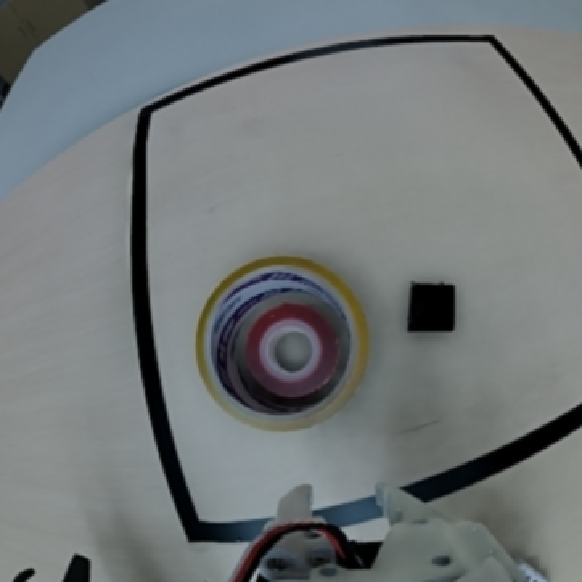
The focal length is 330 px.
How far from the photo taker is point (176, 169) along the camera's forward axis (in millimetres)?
270

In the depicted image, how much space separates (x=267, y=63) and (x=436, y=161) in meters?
0.208

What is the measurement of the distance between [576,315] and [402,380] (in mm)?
146

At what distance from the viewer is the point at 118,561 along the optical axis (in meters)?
0.191

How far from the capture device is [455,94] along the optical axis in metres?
0.244

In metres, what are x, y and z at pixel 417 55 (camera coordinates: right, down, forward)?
(0.122, -0.249, 0.265)

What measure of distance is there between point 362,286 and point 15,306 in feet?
1.176

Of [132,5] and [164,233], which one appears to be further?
[132,5]

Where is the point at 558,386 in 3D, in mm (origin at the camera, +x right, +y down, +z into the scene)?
(185, 68, 169)

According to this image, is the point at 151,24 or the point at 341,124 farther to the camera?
the point at 151,24

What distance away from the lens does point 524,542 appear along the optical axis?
143mm

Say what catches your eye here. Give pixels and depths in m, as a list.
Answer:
- small red tape roll (327, 356): 0.189 m
- large yellow tape roll (213, 327): 0.180 m

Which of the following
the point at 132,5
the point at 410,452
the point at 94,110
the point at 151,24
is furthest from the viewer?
the point at 132,5

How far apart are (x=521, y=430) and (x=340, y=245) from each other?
7.17 inches

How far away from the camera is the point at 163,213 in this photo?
260 millimetres

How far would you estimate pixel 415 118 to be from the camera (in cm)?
24.3

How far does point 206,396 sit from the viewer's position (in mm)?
214

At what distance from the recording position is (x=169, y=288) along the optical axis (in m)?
0.240
